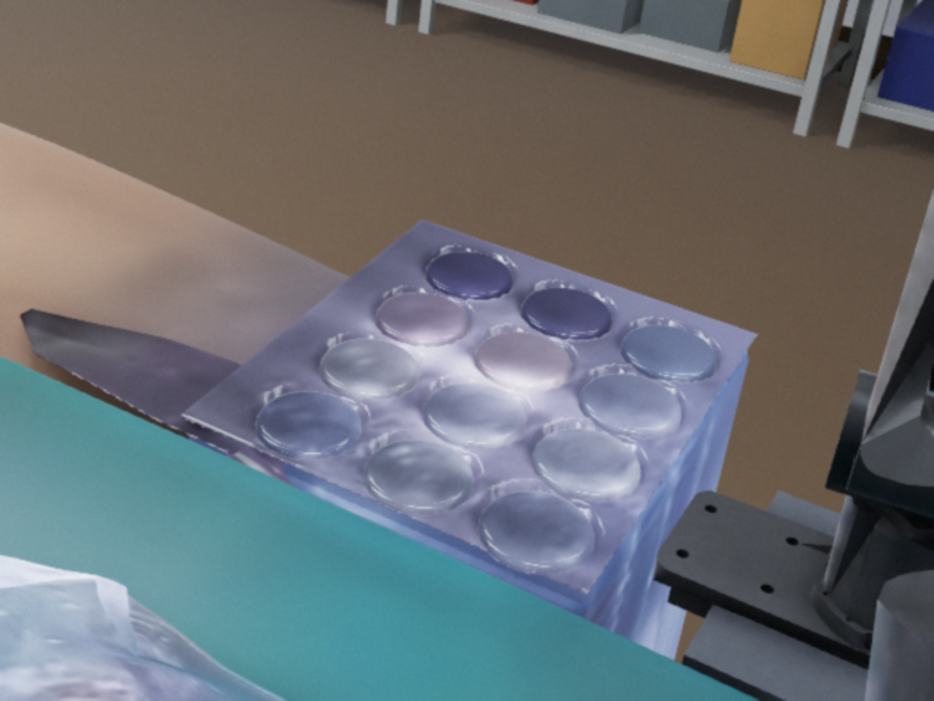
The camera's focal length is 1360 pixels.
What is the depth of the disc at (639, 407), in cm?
80.0
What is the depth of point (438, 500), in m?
0.730
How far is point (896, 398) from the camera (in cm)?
16.3
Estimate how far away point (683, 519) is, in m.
0.647
